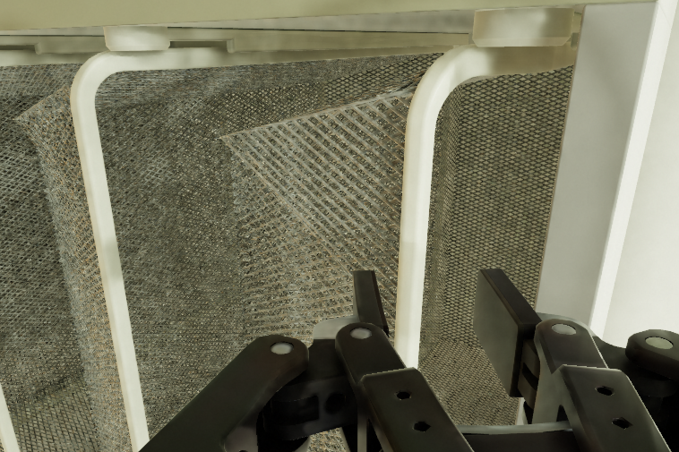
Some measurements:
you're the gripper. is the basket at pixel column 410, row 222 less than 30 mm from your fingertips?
Nope.
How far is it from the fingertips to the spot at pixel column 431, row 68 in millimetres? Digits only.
83
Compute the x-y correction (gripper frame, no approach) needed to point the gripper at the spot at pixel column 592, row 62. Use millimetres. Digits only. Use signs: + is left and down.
-47, -70
